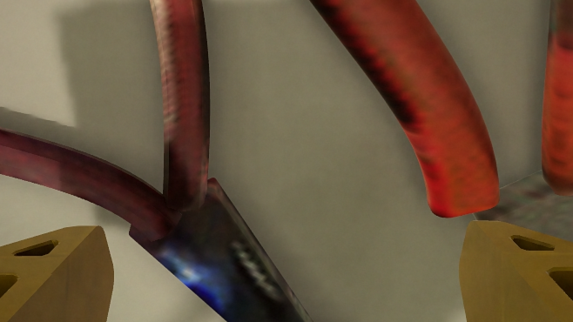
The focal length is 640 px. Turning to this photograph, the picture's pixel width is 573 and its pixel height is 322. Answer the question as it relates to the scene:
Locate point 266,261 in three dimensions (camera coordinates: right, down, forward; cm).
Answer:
(-0.6, 2.9, 18.4)

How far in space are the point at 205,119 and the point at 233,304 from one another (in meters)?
0.06

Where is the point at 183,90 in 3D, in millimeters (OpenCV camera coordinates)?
(-23, -16, 147)

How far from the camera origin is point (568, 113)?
157mm

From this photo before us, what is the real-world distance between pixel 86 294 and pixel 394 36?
84 millimetres

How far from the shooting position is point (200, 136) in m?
0.15

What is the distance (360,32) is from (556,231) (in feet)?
0.28

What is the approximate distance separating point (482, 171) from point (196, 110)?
74 mm

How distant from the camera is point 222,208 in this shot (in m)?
0.17

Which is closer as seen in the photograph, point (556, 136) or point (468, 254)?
point (468, 254)

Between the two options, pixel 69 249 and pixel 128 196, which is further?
pixel 128 196

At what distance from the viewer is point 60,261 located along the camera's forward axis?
0.10m

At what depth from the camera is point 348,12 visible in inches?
5.48

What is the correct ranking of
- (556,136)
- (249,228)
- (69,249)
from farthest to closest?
(249,228), (556,136), (69,249)

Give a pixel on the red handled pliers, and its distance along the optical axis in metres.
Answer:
(206,257), 0.177 metres

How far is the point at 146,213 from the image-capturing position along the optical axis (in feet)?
0.53

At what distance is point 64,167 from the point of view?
0.15 meters

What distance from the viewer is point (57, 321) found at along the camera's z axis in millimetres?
95
